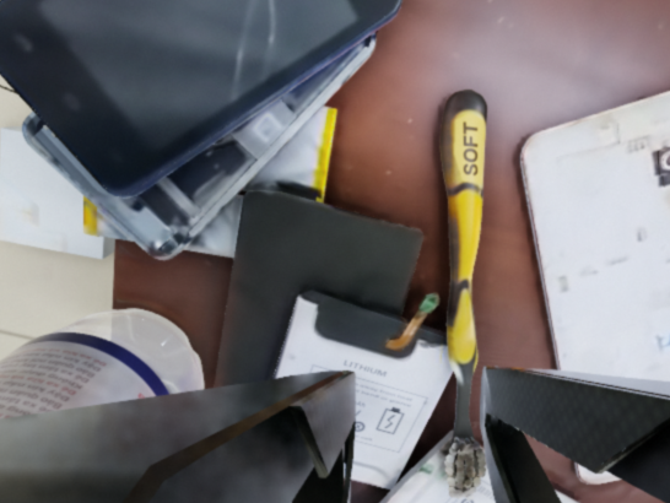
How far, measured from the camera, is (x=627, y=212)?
0.507ft

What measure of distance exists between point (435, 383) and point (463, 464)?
3.6 cm

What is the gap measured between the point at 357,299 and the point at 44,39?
0.132 metres

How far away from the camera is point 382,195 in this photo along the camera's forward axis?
0.166 meters

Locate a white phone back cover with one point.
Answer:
(650, 255)

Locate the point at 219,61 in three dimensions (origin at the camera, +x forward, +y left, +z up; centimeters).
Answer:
(13.1, 3.4, 5.7)

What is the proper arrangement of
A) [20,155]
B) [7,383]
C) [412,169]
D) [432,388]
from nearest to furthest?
[7,383], [412,169], [432,388], [20,155]

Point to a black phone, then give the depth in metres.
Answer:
(221, 3), 0.126 metres

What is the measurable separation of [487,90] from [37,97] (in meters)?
0.148

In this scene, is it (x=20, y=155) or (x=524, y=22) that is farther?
(x=20, y=155)

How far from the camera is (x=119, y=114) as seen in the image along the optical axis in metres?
0.140

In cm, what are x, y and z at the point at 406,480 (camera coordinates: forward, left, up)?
(19.5, -3.5, -11.1)

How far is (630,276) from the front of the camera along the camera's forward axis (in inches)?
6.40

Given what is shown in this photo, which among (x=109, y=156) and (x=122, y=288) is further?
(x=122, y=288)

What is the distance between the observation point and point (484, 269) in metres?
0.171

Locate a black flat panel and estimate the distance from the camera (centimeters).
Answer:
(274, 250), 16.9 centimeters

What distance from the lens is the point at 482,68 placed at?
14.7 cm

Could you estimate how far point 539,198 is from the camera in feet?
0.514

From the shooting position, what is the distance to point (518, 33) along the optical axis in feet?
0.465

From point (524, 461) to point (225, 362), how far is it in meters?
0.147
